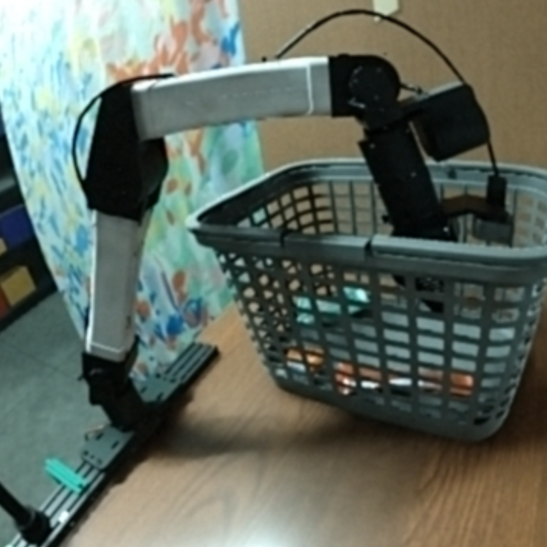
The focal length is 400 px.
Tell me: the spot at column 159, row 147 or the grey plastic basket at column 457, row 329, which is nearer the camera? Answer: the spot at column 159, row 147
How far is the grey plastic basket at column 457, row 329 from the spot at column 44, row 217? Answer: 173.4 cm
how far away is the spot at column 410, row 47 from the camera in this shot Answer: 64.2 cm
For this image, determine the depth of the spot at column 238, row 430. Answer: 54.0 cm
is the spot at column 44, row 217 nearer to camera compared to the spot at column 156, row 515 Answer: no
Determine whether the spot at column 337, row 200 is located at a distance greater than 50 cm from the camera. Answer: yes
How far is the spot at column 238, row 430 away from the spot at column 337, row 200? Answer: 53.7 cm
